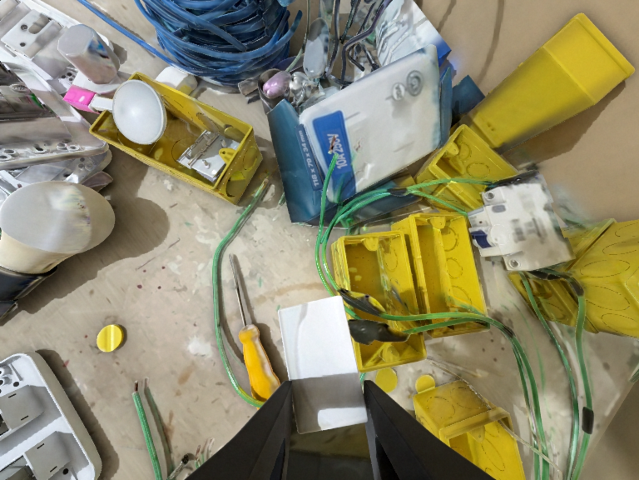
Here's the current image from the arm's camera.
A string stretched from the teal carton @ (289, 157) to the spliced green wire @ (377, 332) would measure 15.6 cm.
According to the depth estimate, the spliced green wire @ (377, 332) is 12.8 cm from the camera.
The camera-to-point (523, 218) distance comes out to 15.7 cm.
